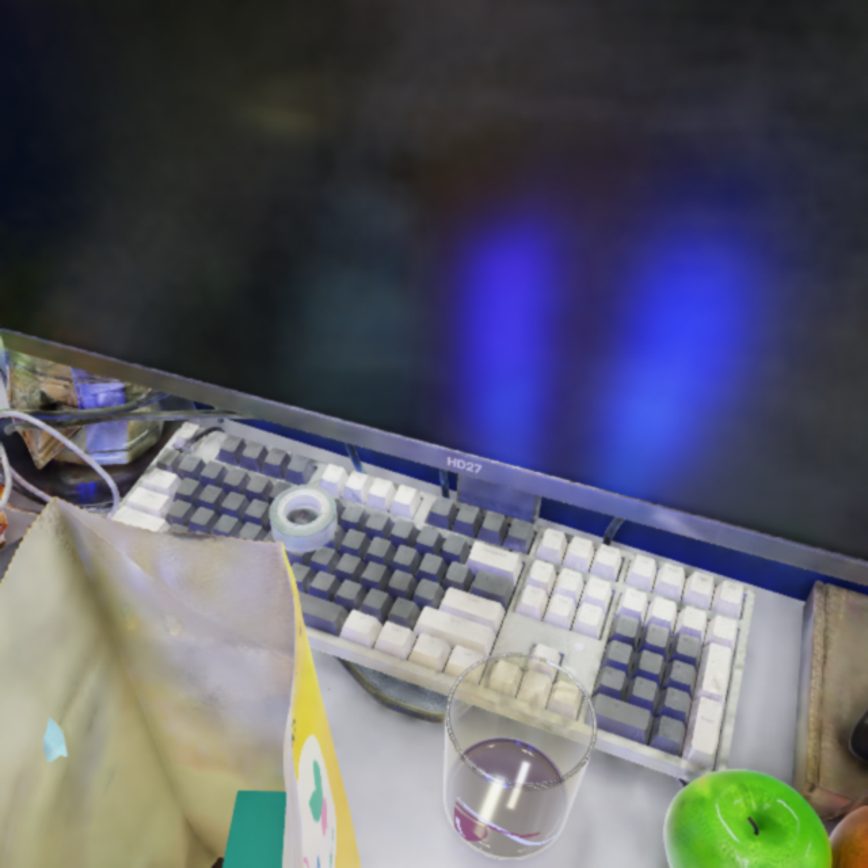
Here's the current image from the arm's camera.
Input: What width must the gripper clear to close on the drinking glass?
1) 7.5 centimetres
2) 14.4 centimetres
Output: 1
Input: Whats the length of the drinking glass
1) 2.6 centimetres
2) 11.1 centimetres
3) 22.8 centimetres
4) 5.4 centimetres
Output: 2
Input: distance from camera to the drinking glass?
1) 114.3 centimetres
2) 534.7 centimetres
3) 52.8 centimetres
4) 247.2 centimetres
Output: 3
